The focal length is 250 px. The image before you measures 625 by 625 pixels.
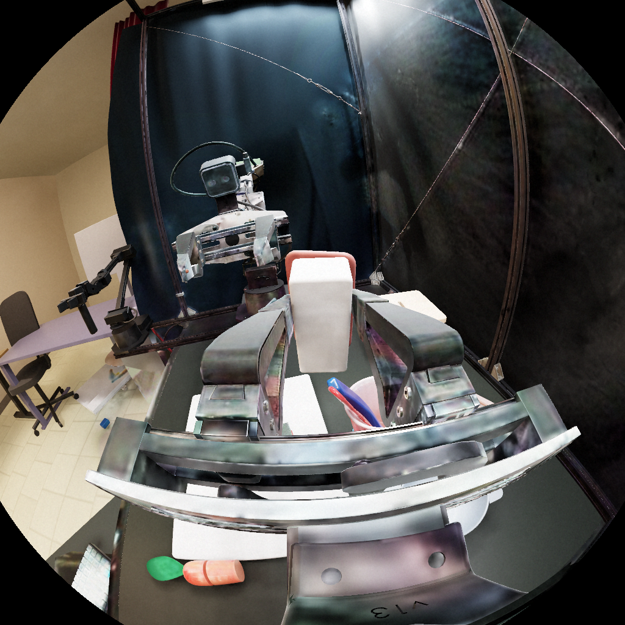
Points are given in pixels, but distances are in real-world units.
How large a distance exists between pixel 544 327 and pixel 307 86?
933 mm

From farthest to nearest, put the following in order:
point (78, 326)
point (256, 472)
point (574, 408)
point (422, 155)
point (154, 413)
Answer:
point (78, 326), point (422, 155), point (154, 413), point (574, 408), point (256, 472)

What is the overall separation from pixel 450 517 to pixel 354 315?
33.2 cm

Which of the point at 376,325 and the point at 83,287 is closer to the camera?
the point at 376,325

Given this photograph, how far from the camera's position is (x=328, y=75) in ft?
1.942

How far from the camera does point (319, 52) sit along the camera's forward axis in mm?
544

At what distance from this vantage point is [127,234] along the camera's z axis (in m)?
0.765

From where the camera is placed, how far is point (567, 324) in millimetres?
243

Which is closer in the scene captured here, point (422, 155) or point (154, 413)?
point (154, 413)

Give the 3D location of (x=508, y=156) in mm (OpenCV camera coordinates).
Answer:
(330, -262, 273)

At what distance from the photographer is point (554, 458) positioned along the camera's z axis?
9.03 inches

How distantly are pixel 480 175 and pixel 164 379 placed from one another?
0.867m

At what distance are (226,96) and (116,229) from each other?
3.842 feet

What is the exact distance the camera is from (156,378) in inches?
50.71

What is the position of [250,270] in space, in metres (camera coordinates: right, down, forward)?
(-0.179, -0.121, 0.706)

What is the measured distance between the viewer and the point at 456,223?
469mm

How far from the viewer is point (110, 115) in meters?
0.486
